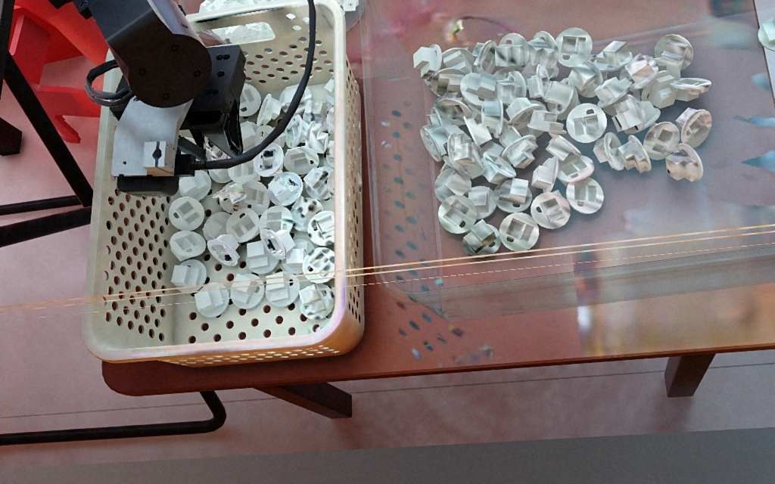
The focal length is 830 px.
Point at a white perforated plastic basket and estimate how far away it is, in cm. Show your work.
Location: (345, 311)
Opposite edges: (84, 342), (363, 313)
Span in the image = sqrt((363 - 84)^2 + (342 - 313)^2) = 281 px
Physical span ≈ 22.5 cm
Distance = focal length * physical span / span in the image = 830 * 22.5 / 281 = 66.5 cm
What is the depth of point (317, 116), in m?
0.80
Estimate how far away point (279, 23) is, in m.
0.74
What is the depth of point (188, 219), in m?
0.80
